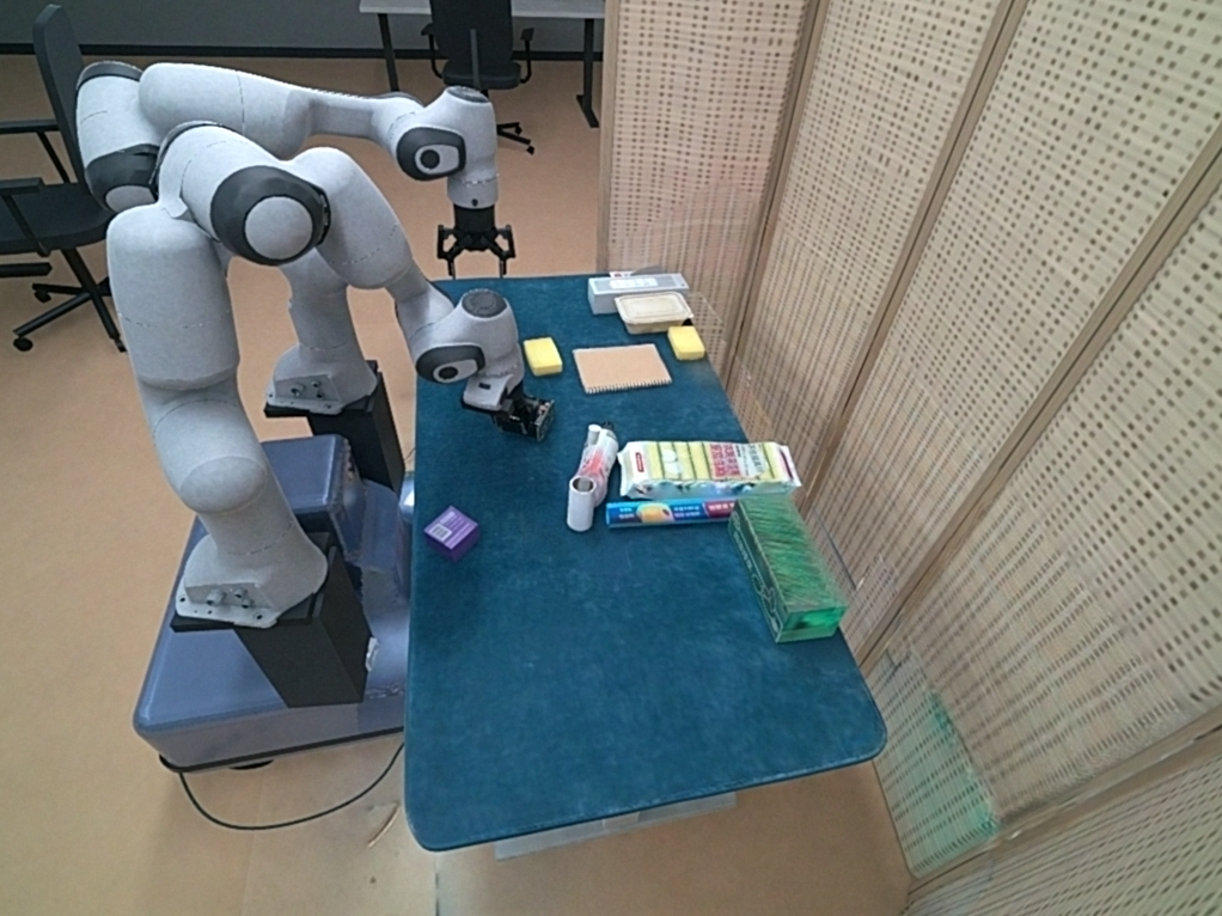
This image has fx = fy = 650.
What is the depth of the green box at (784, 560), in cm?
109.3
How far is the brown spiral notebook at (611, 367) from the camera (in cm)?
160.6
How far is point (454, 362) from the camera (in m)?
1.031
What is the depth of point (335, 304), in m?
1.249
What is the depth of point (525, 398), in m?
1.223
